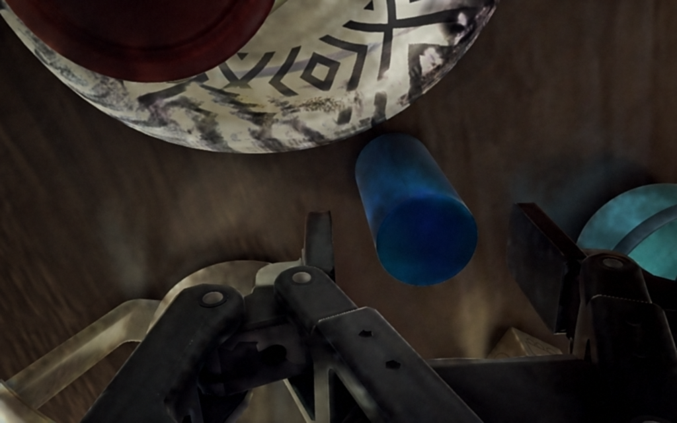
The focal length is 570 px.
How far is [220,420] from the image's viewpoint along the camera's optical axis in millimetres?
116

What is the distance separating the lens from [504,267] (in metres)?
0.238

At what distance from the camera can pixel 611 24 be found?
20.0 cm

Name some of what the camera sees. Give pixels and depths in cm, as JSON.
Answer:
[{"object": "blue cylinder block", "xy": [438, 231], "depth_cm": 16.0}]

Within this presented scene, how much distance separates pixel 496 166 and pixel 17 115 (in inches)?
6.83

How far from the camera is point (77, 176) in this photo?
8.20 inches

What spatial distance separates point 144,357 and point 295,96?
0.319 ft

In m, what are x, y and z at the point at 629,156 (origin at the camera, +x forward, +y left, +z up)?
(0.222, -0.112, 0.021)

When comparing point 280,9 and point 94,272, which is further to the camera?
point 94,272

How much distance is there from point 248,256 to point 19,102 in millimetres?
97

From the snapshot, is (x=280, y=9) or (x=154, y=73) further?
(x=280, y=9)

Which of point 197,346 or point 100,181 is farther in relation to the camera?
point 100,181

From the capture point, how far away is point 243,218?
220 mm

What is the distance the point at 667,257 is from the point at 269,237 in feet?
0.532

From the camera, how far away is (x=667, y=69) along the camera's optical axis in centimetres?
20.8

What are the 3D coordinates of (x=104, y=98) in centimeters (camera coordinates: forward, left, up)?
(16.0, 6.5, 3.2)

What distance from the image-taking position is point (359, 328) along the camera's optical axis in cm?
9.7

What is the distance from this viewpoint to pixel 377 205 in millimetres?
169
